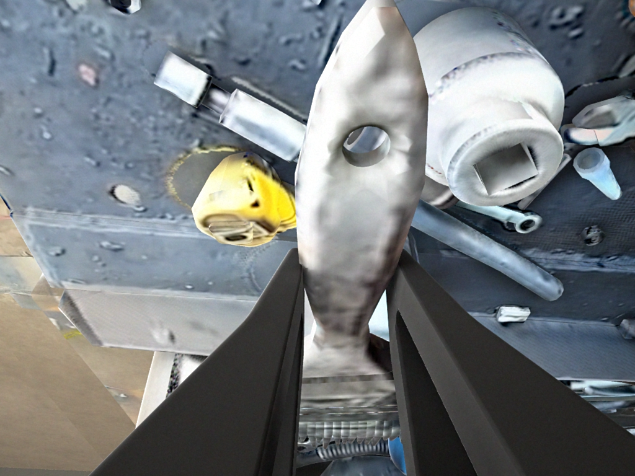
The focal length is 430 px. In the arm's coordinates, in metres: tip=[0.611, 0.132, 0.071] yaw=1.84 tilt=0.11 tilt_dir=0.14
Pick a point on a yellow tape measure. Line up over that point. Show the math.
Yellow tape measure: pixel (248, 212)
Going straight down, the gripper lands at: (336, 33)
Error right in the picture ~ -0.046 m
Error up in the picture ~ -0.080 m
Picture right, in the arm's axes = (cos(yaw), sin(yaw)) = (cos(1.84), sin(1.84)) = (-0.266, 0.964)
Picture up, in the arm's axes = (-sin(yaw), cos(yaw)) = (-0.964, -0.266)
Move = error right * picture right + error up * picture up = -0.046 * (-0.266, 0.964) + (-0.080) * (-0.964, -0.266) = (0.089, -0.023) m
Goal = tip + move = (0.611, 0.132) + (0.089, -0.023) = (0.700, 0.109) m
Length of the move = sqrt(0.089**2 + (-0.023)**2) = 0.092 m
Lined up already (within 0.02 m)? 0.092 >= 0.02, so no
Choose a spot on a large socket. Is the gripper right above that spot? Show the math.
Large socket: pixel (470, 110)
Going straight down, the gripper lands at: (336, 33)
Error right in the picture ~ 0.050 m
Error up in the picture ~ -0.003 m
Picture right, in the arm's axes = (cos(yaw), sin(yaw)) = (cos(1.84), sin(1.84)) = (-0.266, 0.964)
Picture up, in the arm's axes = (-sin(yaw), cos(yaw)) = (-0.964, -0.266)
Move = error right * picture right + error up * picture up = 0.050 * (-0.266, 0.964) + (-0.003) * (-0.964, -0.266) = (-0.010, 0.049) m
Goal = tip + move = (0.611, 0.132) + (-0.010, 0.049) = (0.601, 0.181) m
Length of the move = sqrt((-0.010)**2 + 0.049**2) = 0.050 m
Lined up (within 0.02 m)? 0.050 >= 0.02, so no
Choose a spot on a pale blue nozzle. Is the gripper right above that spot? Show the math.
Pale blue nozzle: pixel (589, 163)
Going straight down, the gripper lands at: (336, 33)
Error right in the picture ~ 0.145 m
Error up in the picture ~ -0.067 m
Picture right, in the arm's axes = (cos(yaw), sin(yaw)) = (cos(1.84), sin(1.84)) = (-0.266, 0.964)
Picture up, in the arm's axes = (-sin(yaw), cos(yaw)) = (-0.964, -0.266)
Move = error right * picture right + error up * picture up = 0.145 * (-0.266, 0.964) + (-0.067) * (-0.964, -0.266) = (0.026, 0.158) m
Goal = tip + move = (0.611, 0.132) + (0.026, 0.158) = (0.637, 0.290) m
Length of the move = sqrt(0.026**2 + 0.158**2) = 0.160 m
Lined up (within 0.02 m)? 0.160 >= 0.02, so no
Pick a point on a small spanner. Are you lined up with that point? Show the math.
Small spanner: pixel (523, 217)
Going straight down, the gripper lands at: (336, 33)
Error right in the picture ~ 0.126 m
Error up in the picture ~ -0.114 m
Picture right, in the arm's axes = (cos(yaw), sin(yaw)) = (cos(1.84), sin(1.84)) = (-0.266, 0.964)
Picture up, in the arm's axes = (-sin(yaw), cos(yaw)) = (-0.964, -0.266)
Move = error right * picture right + error up * picture up = 0.126 * (-0.266, 0.964) + (-0.114) * (-0.964, -0.266) = (0.076, 0.152) m
Goal = tip + move = (0.611, 0.132) + (0.076, 0.152) = (0.687, 0.284) m
Length of the move = sqrt(0.076**2 + 0.152**2) = 0.170 m
Lined up (within 0.02 m)? 0.170 >= 0.02, so no
